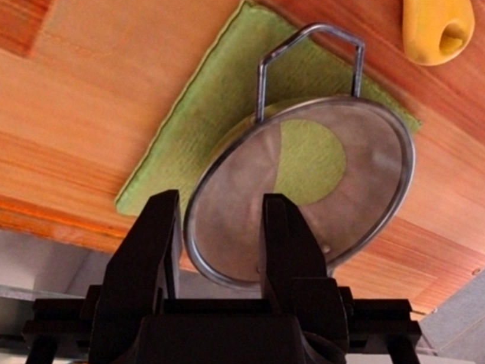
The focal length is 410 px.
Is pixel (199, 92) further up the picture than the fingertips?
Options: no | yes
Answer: yes
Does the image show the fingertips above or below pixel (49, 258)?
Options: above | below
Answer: above
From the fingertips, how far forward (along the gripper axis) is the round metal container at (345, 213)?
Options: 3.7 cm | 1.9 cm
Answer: 3.7 cm
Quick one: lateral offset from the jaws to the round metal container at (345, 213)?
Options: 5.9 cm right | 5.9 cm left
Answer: 5.9 cm right
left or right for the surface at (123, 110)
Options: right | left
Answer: left
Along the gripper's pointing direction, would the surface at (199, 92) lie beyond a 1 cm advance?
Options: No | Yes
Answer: Yes
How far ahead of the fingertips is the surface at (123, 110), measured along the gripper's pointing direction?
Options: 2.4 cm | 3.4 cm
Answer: 3.4 cm
